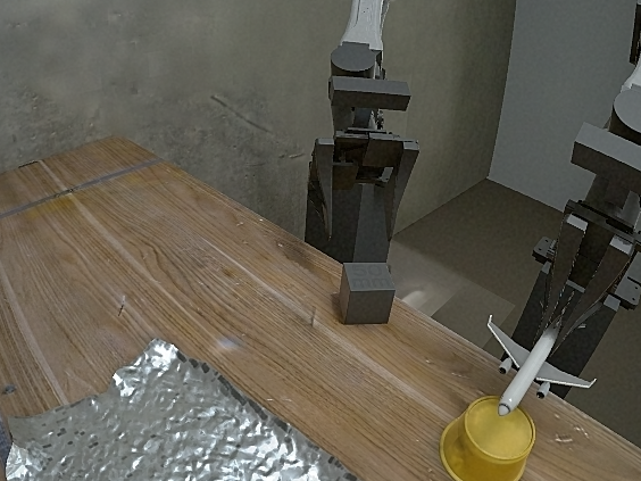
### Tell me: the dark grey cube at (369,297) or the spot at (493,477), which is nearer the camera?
the spot at (493,477)

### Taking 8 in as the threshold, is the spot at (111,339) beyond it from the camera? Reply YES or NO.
YES.

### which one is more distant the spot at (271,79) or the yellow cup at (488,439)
I think the spot at (271,79).

